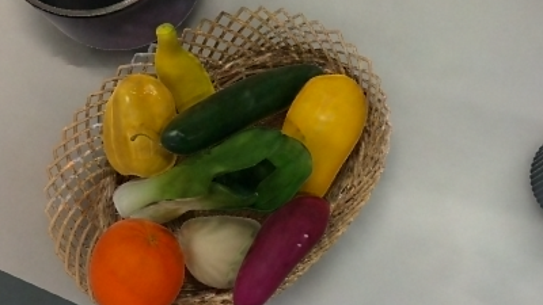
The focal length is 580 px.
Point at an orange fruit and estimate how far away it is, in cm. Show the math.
Position in the image: (154, 260)
Edges: (89, 272), (184, 272)
Apparent size = 184 - 89 = 95 px
Actual size ≈ 7.4 cm
Depth = focal length · actual size / apparent size = 580 · 7.4 / 95 = 45.2 cm
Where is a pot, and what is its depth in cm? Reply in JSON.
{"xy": [135, 30], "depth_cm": 54.3}
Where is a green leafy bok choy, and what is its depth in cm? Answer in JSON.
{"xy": [270, 171], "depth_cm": 51.2}
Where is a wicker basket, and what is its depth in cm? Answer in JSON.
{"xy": [361, 159], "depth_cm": 53.7}
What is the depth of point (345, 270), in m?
0.55
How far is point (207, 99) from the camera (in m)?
0.49
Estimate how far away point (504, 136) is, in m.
0.57
